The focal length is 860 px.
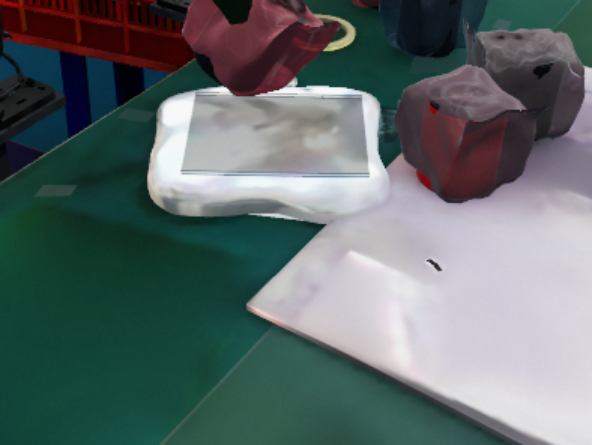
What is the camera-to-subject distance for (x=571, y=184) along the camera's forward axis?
0.902 m

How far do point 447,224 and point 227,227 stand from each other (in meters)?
0.212

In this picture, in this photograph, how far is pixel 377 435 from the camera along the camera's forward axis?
65.8cm

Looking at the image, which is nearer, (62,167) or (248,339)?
(248,339)

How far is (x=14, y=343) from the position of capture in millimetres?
713

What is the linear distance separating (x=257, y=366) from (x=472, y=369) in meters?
0.171

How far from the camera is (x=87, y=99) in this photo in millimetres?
1794

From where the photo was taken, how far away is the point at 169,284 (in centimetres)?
77.6

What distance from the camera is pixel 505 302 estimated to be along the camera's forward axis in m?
0.763

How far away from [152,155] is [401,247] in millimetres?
284

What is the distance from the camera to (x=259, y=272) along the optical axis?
2.599 feet

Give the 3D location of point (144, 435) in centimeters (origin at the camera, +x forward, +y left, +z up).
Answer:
(64.8, 11.4, -16.0)

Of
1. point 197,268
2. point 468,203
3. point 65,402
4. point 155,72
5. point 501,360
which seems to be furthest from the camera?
point 155,72

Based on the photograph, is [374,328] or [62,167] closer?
[374,328]

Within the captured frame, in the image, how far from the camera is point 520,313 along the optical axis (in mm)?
754

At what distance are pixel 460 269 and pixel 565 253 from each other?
0.104 metres

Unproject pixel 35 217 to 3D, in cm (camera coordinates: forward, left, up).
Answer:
(84.5, 26.1, 0.5)
